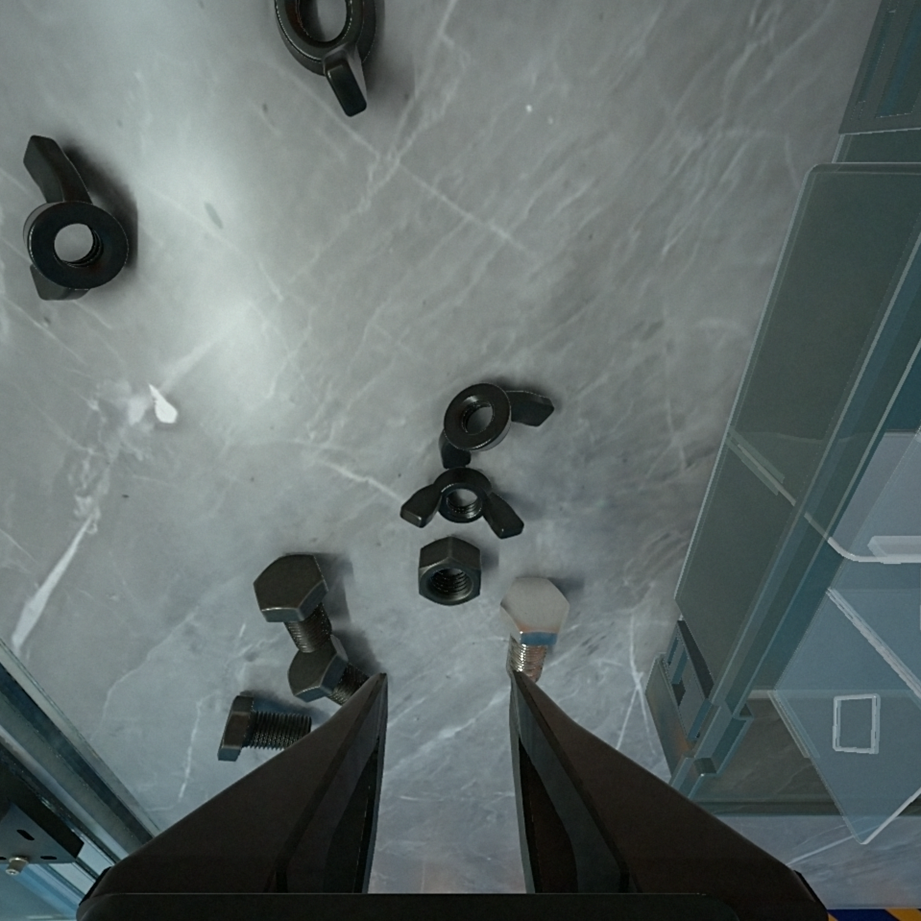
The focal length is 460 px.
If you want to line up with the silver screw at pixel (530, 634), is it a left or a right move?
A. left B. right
B
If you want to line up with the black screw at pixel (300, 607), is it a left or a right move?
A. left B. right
A
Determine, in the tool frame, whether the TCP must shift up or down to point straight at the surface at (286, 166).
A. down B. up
B
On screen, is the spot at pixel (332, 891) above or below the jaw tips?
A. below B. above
A
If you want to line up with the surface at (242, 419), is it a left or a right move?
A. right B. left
B
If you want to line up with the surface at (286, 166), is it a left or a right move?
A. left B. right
A
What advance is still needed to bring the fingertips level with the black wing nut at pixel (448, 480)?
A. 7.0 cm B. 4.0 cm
B
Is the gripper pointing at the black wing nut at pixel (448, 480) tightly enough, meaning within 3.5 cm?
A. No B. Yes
A
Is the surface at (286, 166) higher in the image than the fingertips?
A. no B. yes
B
